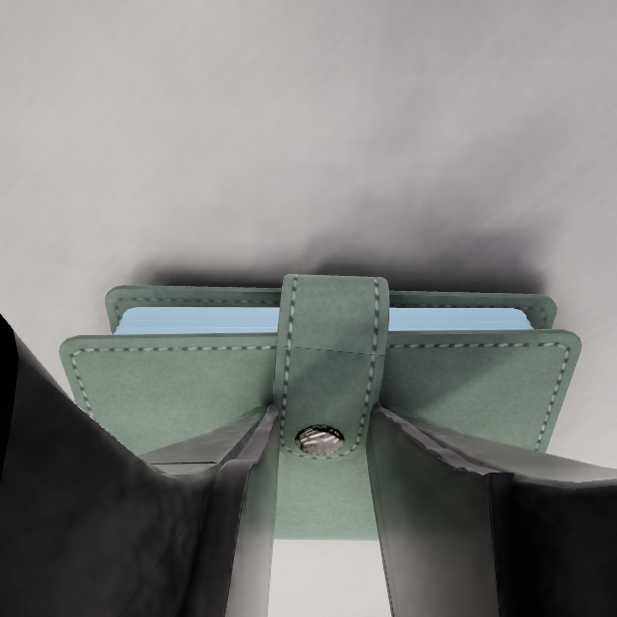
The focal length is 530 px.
- distance camera the spot at (136, 200)
Answer in cm. Roughly is fine.
- about 12 cm
- What's the distance from my viewpoint to the spot at (239, 200) in cm? Roughly is fine.
- about 12 cm
- Where along the depth axis is the spot at (574, 254), counting from the camera in cm? Roughly is fine.
- about 13 cm
- Compare the depth of the spot at (153, 358) and the spot at (98, 326). Which is farther?
- the spot at (98, 326)
- Estimate, in the real 3D scene, the distance from the spot at (239, 200) to the spot at (98, 326). Answer in cm. Roughly is fine.
- about 5 cm
- How far into the scene is the spot at (202, 142), counting from the camera in cm? Roughly is fine.
- about 11 cm
- How far are the spot at (574, 254) and the spot at (153, 358) from each other in cm? Roughly is fine.
- about 10 cm
- What distance separates the spot at (357, 331) from the camera in cm? Roughly is fine.
- about 10 cm
